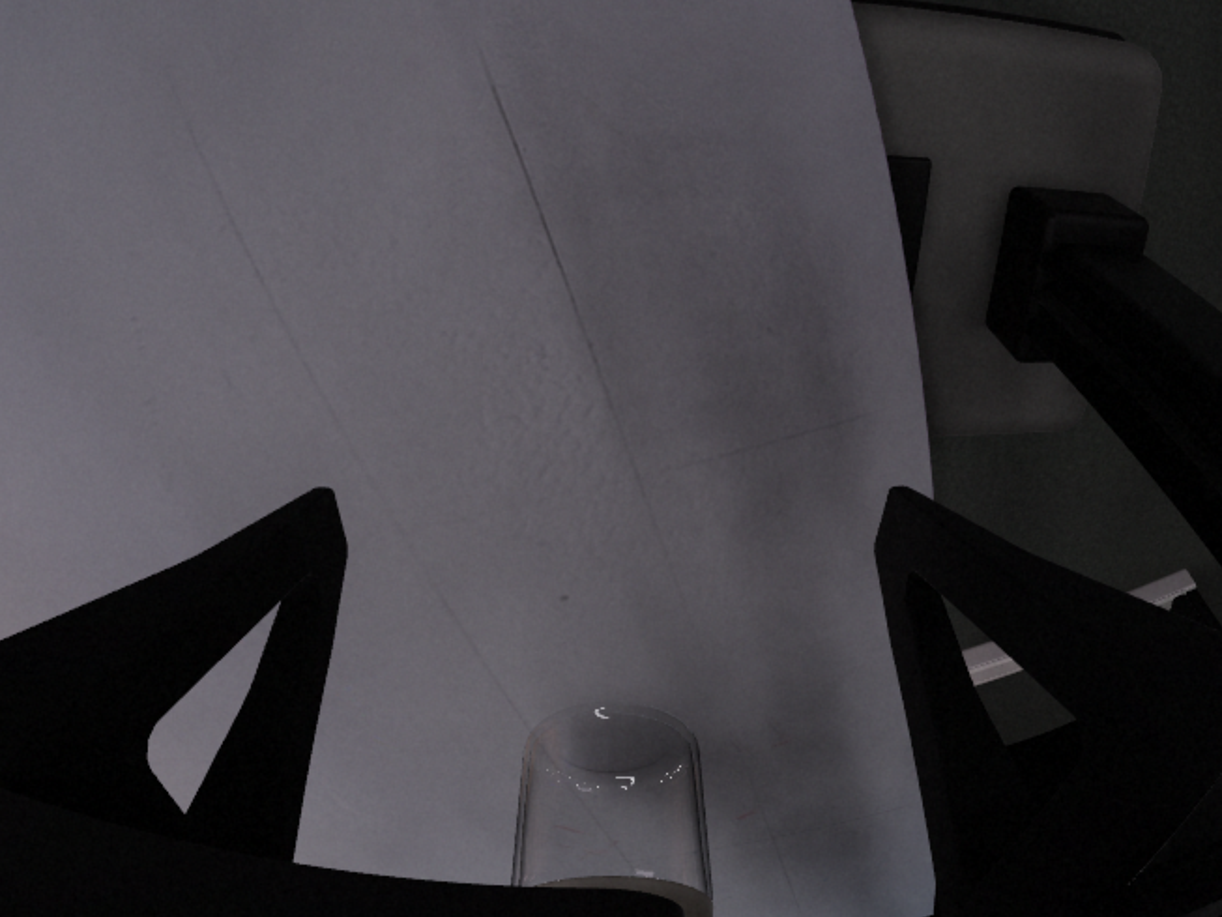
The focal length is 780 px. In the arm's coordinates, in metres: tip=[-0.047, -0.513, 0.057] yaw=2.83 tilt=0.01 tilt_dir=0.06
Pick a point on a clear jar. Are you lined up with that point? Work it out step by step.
Clear jar: at (573, 822)
Spot straight below the gripper: (610, 254)
Gap right in the image: about -0.013 m
Gap up in the image: about -0.206 m
Image right, in the arm's axes = (cos(yaw), sin(yaw)) = (cos(2.83), sin(2.83)) = (-0.952, 0.307)
Image up, in the arm's axes = (-sin(yaw), cos(yaw)) = (-0.307, -0.952)
Move = gap right * image right + gap up * image up = -0.013 * (-0.952, 0.307) + (-0.206) * (-0.307, -0.952) = (0.076, 0.192) m
Goal = tip + move = (-0.047, -0.513) + (0.076, 0.192) = (0.029, -0.321) m
Length of the move = sqrt(0.076^2 + 0.192^2) = 0.206 m
Lined up (within 0.02 m)? 0.206 >= 0.02, so no
